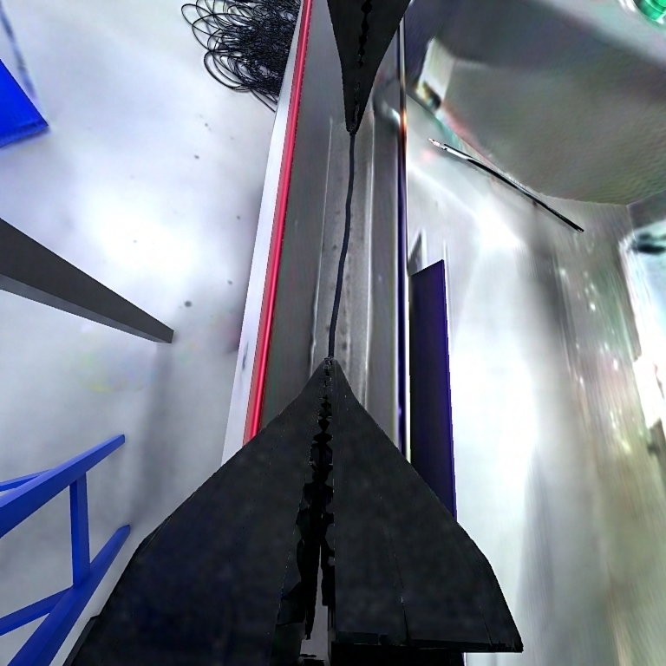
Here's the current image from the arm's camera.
Q1. Work out how far the cable at pixel (466, 156) is from the camera's viewpoint.
A1. around 16.5 centimetres

Q2. What is the range offset of the blue stool at pixel (26, 486) behind the industrial machine at pixel (274, 262)?
A2. around 17.8 centimetres

Q3. Distance from camera to pixel (75, 649) minus distance to pixel (594, 661): what is it?
A3. around 30.7 centimetres

